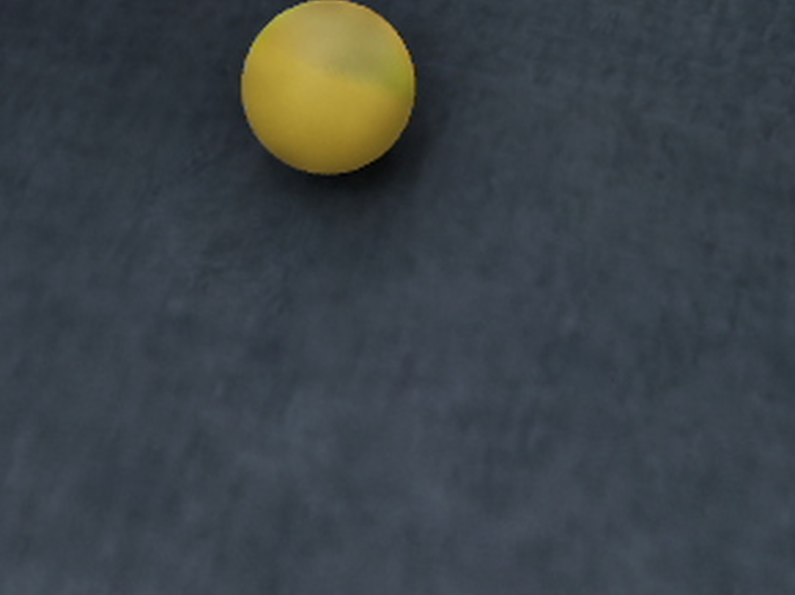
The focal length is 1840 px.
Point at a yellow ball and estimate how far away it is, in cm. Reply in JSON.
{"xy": [341, 89], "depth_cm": 50.7}
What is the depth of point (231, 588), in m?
0.493
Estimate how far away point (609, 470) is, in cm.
49.8
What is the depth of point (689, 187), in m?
0.535
